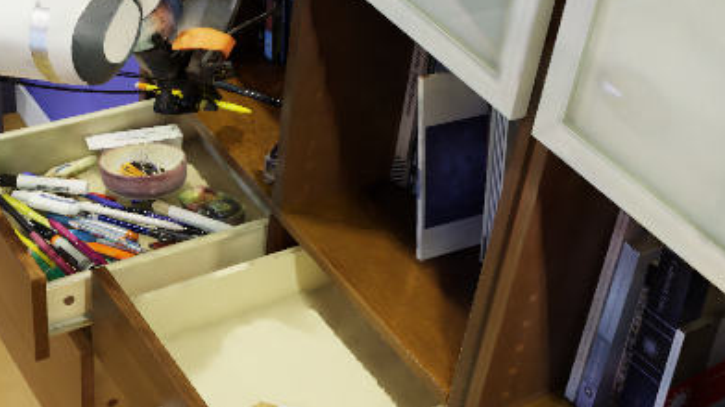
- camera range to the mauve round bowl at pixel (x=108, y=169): 62.6 inches
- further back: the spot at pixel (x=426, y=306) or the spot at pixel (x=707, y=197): the spot at pixel (x=426, y=306)
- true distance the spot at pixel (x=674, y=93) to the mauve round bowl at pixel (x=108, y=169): 36.6 inches
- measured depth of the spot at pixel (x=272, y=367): 54.3 inches
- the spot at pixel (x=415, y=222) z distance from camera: 56.2 inches
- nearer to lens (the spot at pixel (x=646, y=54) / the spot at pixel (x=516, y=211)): the spot at pixel (x=646, y=54)
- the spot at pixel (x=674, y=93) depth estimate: 33.1 inches
